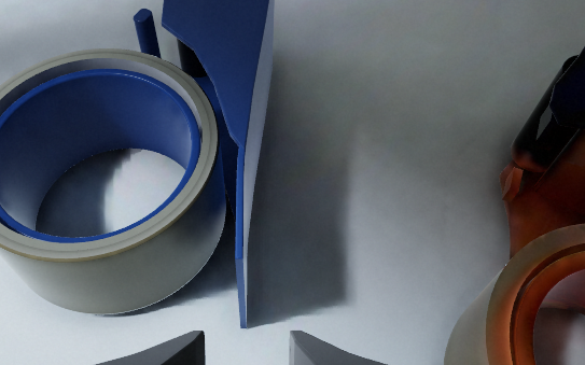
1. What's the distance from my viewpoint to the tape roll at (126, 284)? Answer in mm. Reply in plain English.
Roughly 181 millimetres.
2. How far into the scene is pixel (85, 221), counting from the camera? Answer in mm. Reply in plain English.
Roughly 224 millimetres from the viewpoint.
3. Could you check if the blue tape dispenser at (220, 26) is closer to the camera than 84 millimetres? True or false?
False
